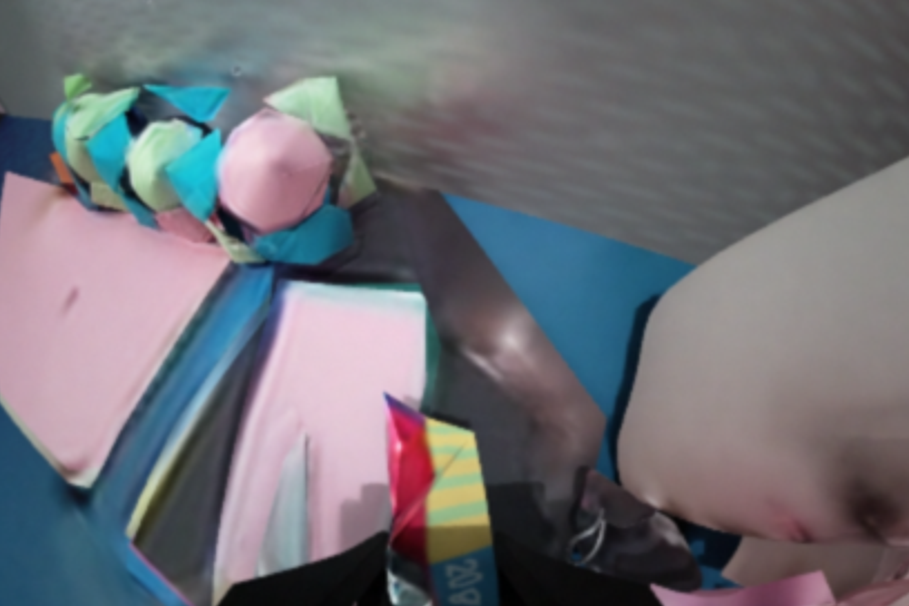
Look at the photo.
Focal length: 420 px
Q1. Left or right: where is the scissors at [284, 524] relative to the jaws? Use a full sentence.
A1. Aligning the TCP with the scissors at [284, 524] requires a shift to the left.

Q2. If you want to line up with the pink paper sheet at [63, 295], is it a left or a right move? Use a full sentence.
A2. The side of the gripper that the pink paper sheet at [63, 295] is on is the left.

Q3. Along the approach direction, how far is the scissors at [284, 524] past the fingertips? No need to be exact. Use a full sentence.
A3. The scissors at [284, 524] lies ahead of the gripper tips, along the gripper axis, by 4 cm.

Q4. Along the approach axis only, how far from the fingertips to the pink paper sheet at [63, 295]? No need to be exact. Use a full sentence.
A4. The remaining forward travel before the fingers are even with the pink paper sheet at [63, 295] is 12 cm.

